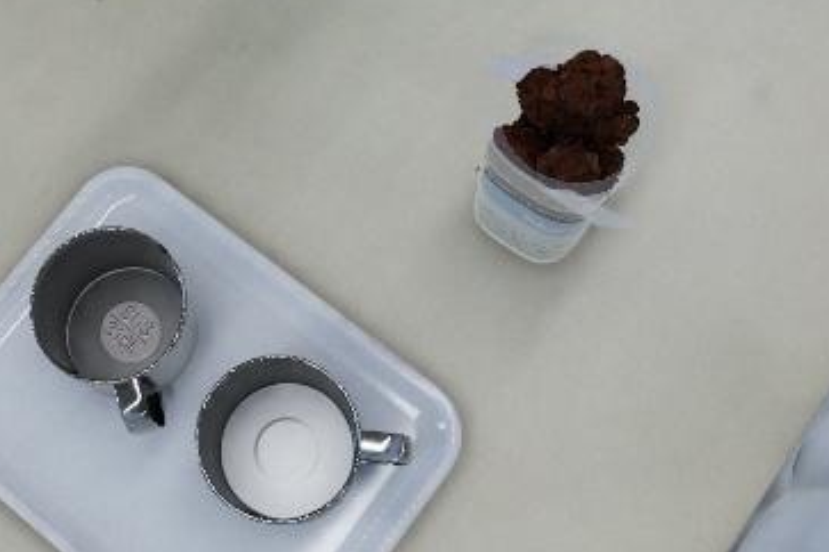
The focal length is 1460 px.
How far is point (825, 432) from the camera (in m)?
0.758
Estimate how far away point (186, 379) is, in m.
0.823
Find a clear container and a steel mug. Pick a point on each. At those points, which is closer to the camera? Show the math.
Clear container: pixel (540, 217), depth ≈ 73.6 cm
Steel mug: pixel (117, 341), depth ≈ 83.3 cm
Depths: 73.6 < 83.3
Closer to the camera: clear container
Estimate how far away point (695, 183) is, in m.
0.836
